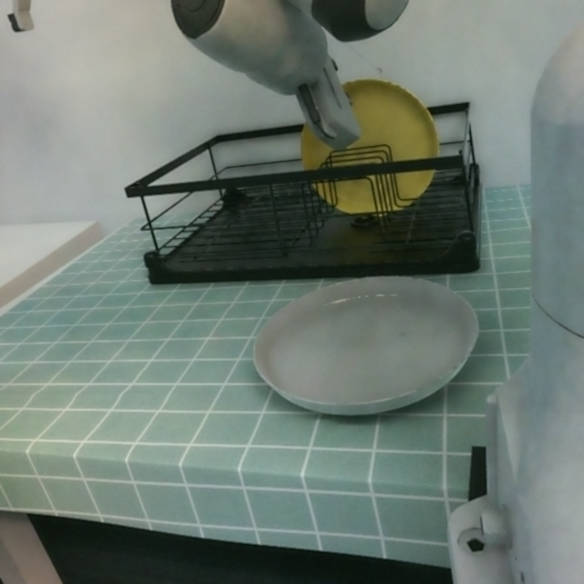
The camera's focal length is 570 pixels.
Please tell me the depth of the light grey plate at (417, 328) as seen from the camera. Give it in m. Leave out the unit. 0.500
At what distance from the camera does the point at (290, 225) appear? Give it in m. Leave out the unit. 0.843
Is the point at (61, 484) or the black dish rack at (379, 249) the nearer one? point at (61, 484)
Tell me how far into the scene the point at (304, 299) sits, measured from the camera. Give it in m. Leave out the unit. 0.555
